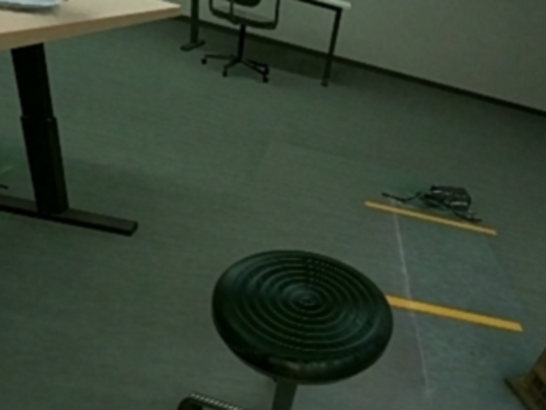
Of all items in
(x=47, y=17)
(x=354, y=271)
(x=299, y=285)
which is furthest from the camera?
(x=47, y=17)

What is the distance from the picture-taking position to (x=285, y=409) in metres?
0.84

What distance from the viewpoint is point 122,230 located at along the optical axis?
1.67 m

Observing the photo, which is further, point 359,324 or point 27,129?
point 27,129

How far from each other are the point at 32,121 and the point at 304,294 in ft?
3.88

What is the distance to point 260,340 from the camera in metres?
0.63

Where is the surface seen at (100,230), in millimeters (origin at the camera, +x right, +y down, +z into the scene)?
(-594, 144, 1687)

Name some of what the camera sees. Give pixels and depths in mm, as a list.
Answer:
- stool (268,329): 654 mm

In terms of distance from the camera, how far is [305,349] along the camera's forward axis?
24.50 inches

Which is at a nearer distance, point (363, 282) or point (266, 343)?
point (266, 343)

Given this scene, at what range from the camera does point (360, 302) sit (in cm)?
74.5

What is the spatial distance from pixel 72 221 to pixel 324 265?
116.2cm

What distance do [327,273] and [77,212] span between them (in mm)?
1211

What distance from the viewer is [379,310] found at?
72.8 centimetres

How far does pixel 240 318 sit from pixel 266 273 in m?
0.14

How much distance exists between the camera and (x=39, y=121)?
5.096 ft

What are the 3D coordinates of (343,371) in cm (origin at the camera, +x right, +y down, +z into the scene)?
(10.9, 26.6, 61.0)

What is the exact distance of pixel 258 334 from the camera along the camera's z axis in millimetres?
641
